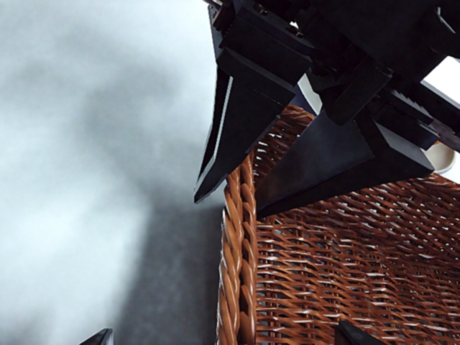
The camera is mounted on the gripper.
[request] What left-right shift would put the TCP in line with the point at (259, 272)? Measure in cm. No need to be exact. Don't use digits.
[reply] two centimetres right
[request] if the hand moves 7 centimetres straight ahead, does it still fall short of the point at (259, 272)
Write 1 for yes and 0 for no.
[reply] 1
[request] Give me the range from the camera to the point at (293, 300). Measure in cm. No need to be exact. Don't use digits.
[reply] twenty-two centimetres
[request] Along the viewing direction, how far away is the point at (428, 313)? Measure in cm. No need to be exact. Don't use digits.
[reply] twenty-seven centimetres
[request] Is the point at (293, 300) left or right of the gripper, and by how much? Measure in cm. No need to be exact. Don't use digits.
[reply] four centimetres right
[request] How far left/right must the TCP travel to sit in line with the point at (428, 313)? Measure in cm. No need to be exact. Don't use digits.
[reply] thirteen centimetres right
